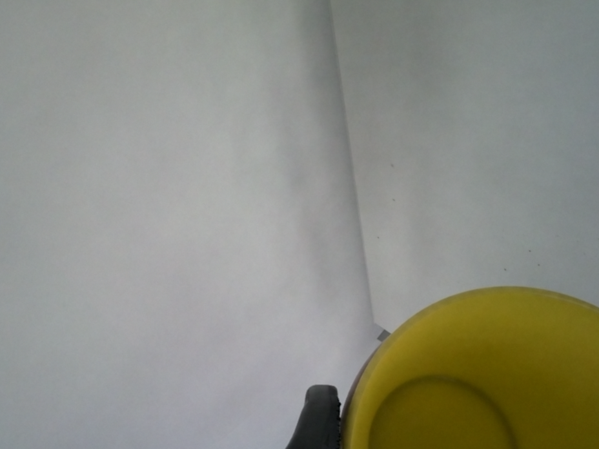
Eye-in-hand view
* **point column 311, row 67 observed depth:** 0.378 meters.
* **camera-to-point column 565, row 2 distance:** 0.247 meters.
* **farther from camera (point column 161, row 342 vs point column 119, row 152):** Point column 161, row 342.
